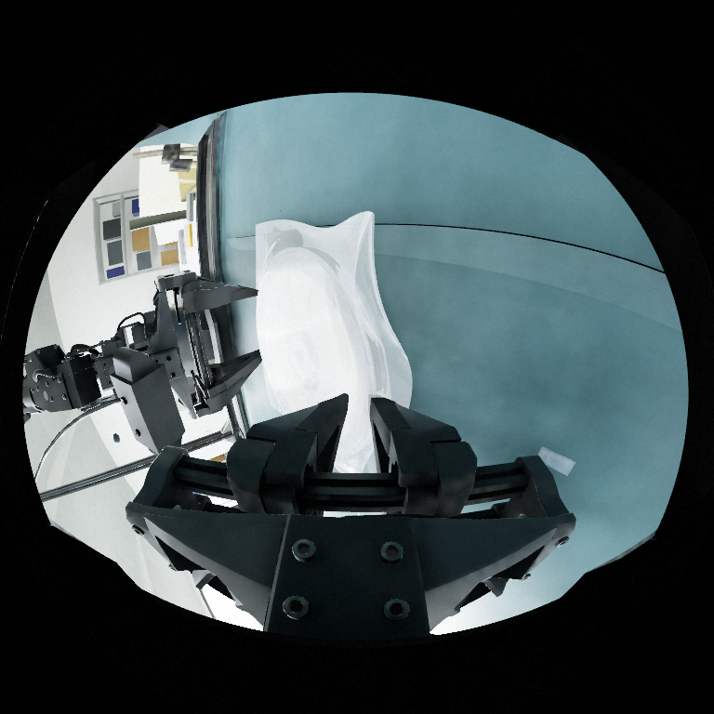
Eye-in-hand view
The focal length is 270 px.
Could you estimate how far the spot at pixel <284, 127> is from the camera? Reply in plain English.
The depth of the spot at pixel <284, 127> is 0.173 m.
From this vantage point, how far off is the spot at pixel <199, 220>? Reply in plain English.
The distance between the lens and the spot at pixel <199, 220> is 0.439 m.
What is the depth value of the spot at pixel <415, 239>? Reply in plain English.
The spot at pixel <415, 239> has a depth from the camera of 0.120 m.
